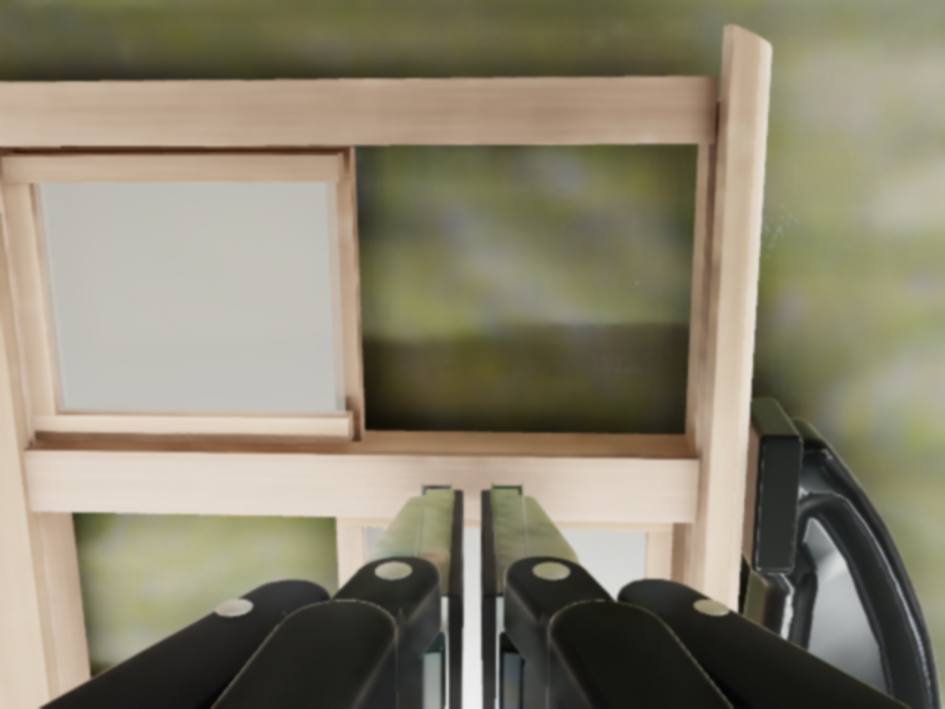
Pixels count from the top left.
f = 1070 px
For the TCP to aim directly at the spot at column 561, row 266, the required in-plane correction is 16 millimetres to the right and 36 millimetres up.
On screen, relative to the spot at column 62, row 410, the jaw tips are lower.
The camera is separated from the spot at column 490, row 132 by 166 millimetres.
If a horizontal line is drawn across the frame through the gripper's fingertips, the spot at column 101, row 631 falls below it.
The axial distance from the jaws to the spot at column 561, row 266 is 35 millimetres.
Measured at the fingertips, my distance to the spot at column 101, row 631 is 89 millimetres.
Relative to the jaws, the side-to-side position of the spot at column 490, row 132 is 3 millimetres to the right.
